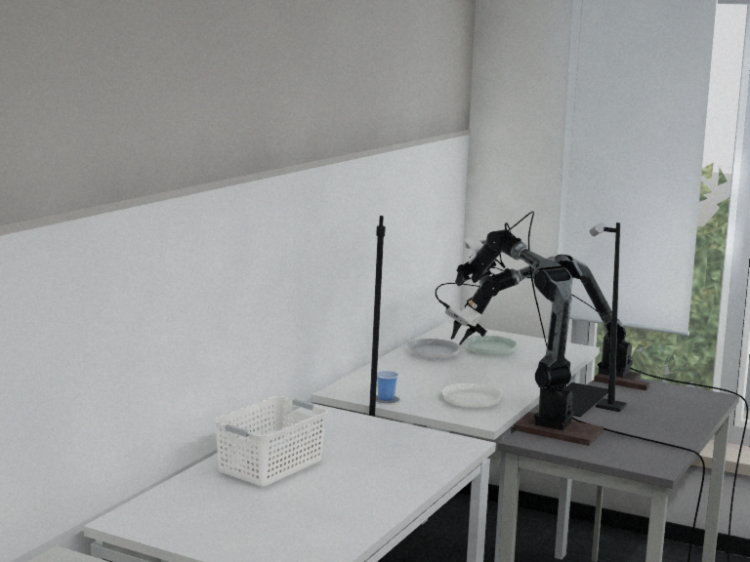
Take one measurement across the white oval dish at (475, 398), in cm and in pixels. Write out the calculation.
True size ≈ 17.9 cm
Opposite edges: (443, 395), (501, 395)
Size in pixels = 501 - 443 = 58 px
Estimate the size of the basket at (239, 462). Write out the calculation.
True size ≈ 29.1 cm
Opposite edges: (217, 460), (325, 420)
Size in pixels = √((325 - 217)² + (460 - 420)²) = 115 px
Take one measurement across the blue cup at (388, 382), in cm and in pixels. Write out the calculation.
True size ≈ 9.6 cm
Opposite edges: (388, 370), (388, 401)
Size in pixels = 401 - 370 = 31 px
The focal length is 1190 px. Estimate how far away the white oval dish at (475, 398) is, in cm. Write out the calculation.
Distance from the camera = focal length · true size / size in pixels = 1190 · 17.9 / 58 = 367.3 cm
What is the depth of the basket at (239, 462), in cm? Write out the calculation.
Distance from the camera = focal length · true size / size in pixels = 1190 · 29.1 / 115 = 301.1 cm
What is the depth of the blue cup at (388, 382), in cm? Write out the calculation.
Distance from the camera = focal length · true size / size in pixels = 1190 · 9.6 / 31 = 368.5 cm
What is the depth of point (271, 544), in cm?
264.6
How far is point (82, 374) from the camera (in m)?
2.688
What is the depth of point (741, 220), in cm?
424.7
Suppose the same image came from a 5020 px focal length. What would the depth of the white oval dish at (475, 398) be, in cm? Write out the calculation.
Distance from the camera = focal length · true size / size in pixels = 5020 · 17.9 / 58 = 1549.3 cm
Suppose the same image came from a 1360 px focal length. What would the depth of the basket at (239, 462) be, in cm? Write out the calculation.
Distance from the camera = focal length · true size / size in pixels = 1360 · 29.1 / 115 = 344.1 cm
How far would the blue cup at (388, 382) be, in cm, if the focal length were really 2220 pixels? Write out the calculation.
Distance from the camera = focal length · true size / size in pixels = 2220 · 9.6 / 31 = 687.5 cm
